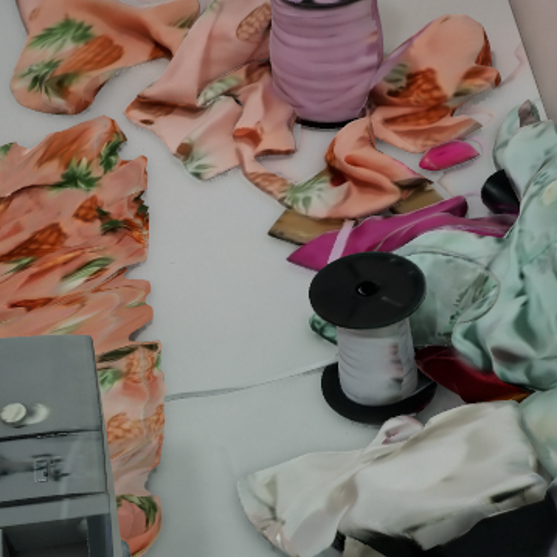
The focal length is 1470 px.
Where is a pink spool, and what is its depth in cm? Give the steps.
Pixel: (329, 38)
Edges: (270, 38), (383, 35)
Apparent size = √((383 - 270)² + (38 - 35)²) = 113 px
Actual size ≈ 11.4 cm
Depth = focal length × actual size / apparent size = 1470 × 11.4 / 113 = 148.3 cm
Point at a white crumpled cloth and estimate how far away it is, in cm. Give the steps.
Pixel: (416, 475)
Edges: (270, 543), (528, 440)
Apparent size = √((528 - 270)² + (543 - 440)²) = 278 px
Actual size ≈ 20.9 cm
Depth = focal length × actual size / apparent size = 1470 × 20.9 / 278 = 110.5 cm
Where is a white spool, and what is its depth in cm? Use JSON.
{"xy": [380, 334], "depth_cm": 117.2}
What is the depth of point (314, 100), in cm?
150.0
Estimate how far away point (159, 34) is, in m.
1.619
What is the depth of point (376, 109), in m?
1.514
